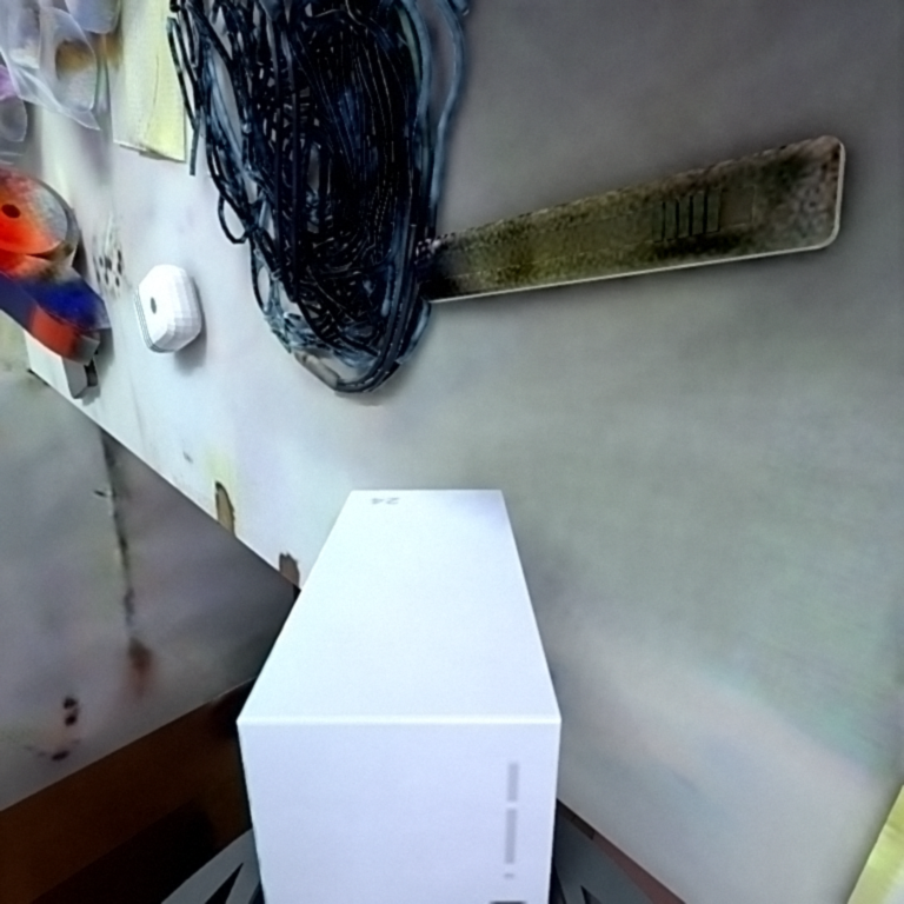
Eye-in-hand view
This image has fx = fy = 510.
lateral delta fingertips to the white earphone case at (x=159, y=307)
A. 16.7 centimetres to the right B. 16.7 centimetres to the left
B
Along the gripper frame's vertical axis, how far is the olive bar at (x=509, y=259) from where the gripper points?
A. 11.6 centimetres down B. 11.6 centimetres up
B
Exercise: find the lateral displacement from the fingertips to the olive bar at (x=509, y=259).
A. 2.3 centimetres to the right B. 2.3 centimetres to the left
A
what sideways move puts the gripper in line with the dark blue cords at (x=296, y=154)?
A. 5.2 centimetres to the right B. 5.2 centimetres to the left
B
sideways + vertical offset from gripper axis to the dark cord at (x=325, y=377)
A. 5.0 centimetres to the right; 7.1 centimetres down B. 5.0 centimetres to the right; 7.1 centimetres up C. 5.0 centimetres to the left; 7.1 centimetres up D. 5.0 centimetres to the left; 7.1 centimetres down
C
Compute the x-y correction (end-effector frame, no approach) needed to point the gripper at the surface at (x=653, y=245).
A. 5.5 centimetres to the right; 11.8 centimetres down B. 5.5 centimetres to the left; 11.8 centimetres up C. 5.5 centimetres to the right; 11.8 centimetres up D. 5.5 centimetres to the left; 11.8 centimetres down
C
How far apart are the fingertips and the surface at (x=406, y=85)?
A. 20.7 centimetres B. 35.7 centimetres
A
